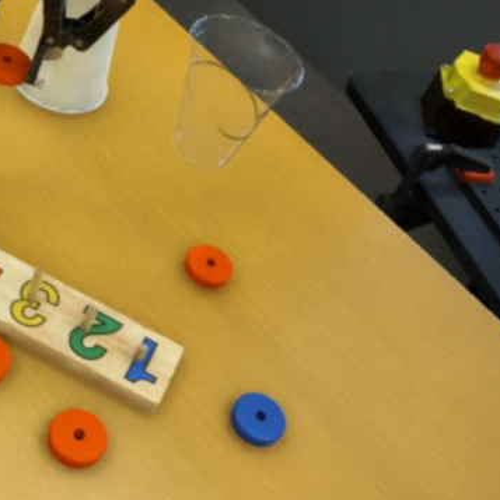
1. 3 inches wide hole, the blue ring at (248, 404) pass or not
yes
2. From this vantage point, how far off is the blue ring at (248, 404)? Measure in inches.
24.8
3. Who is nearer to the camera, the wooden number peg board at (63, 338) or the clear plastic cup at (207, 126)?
wooden number peg board
